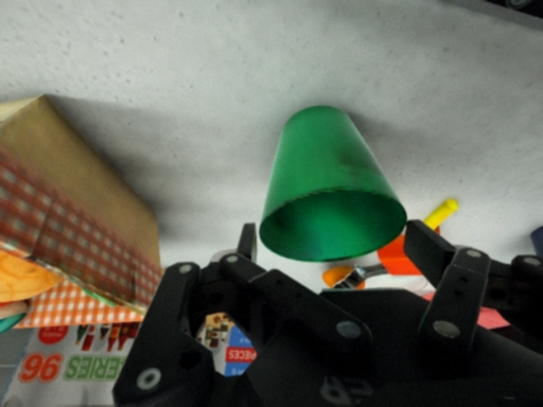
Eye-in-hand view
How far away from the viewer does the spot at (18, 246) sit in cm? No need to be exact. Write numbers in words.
Twelve centimetres.
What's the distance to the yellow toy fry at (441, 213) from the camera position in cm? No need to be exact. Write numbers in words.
Twenty-seven centimetres.
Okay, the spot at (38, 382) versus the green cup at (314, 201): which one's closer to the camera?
The green cup at (314, 201).
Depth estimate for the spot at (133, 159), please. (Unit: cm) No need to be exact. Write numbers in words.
Twenty-two centimetres.
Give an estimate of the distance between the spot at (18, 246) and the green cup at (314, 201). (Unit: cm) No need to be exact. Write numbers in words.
Seventeen centimetres.
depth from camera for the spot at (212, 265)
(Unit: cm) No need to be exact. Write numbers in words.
Twelve centimetres.
